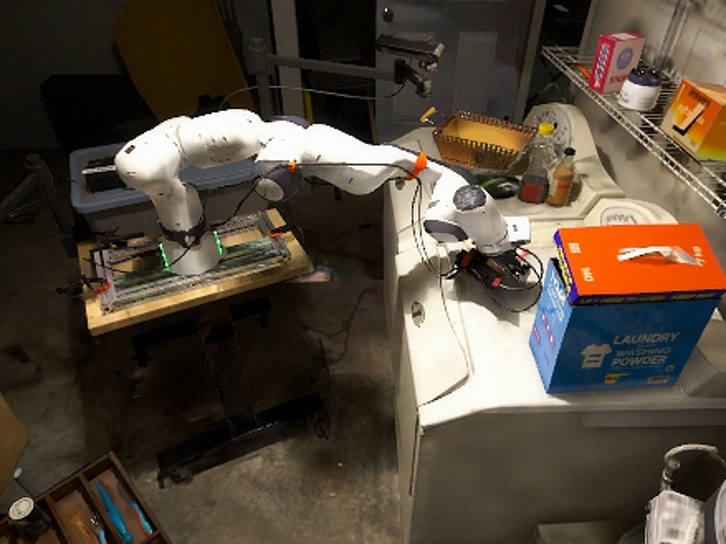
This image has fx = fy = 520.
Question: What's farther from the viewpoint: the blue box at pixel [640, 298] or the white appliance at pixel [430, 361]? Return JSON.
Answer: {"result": "white appliance"}

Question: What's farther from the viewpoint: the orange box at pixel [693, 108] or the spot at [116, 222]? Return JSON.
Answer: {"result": "spot at [116, 222]"}

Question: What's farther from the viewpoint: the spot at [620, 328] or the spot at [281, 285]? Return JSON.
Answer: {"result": "spot at [281, 285]"}

